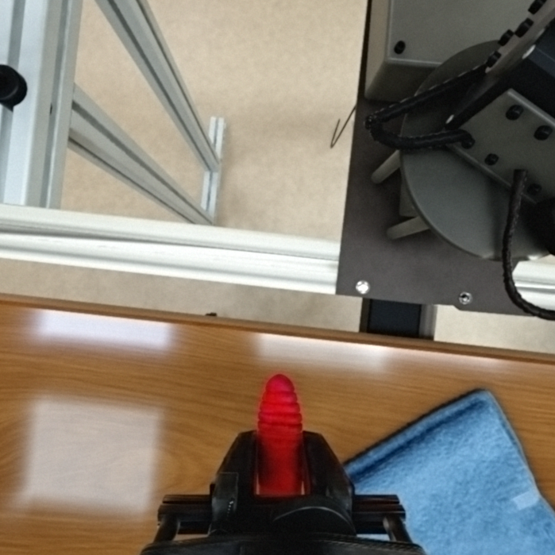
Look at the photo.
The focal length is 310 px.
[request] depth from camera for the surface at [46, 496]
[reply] 236 millimetres.
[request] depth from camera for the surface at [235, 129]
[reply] 876 millimetres.
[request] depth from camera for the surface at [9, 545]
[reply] 236 millimetres.
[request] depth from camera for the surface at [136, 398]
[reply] 237 millimetres.
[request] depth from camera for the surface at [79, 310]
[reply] 237 millimetres.
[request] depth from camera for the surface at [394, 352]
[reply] 240 millimetres.
